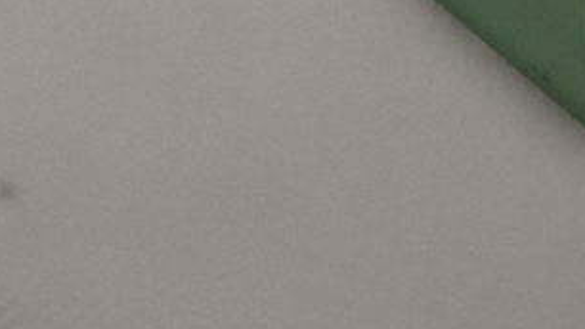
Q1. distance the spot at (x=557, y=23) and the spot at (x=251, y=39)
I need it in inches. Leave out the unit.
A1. 2.2

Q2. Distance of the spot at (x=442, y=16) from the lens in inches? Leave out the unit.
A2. 17.2

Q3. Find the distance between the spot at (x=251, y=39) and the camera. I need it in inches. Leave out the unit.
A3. 17.2

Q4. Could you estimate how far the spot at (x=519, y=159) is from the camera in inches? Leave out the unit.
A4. 16.4

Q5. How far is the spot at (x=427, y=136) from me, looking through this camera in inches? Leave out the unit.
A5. 16.6

